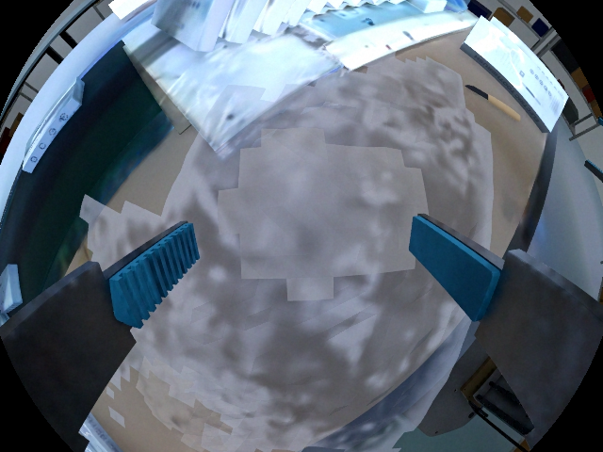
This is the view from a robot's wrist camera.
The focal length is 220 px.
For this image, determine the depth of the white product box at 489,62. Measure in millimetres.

roughly 192 millimetres

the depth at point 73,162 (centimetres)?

roughly 20.5 centimetres

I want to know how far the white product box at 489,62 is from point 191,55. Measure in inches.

roughly 18.0 inches

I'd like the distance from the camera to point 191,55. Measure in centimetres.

roughly 21.2 centimetres

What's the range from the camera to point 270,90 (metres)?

roughly 0.196 metres

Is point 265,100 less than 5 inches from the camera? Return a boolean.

false

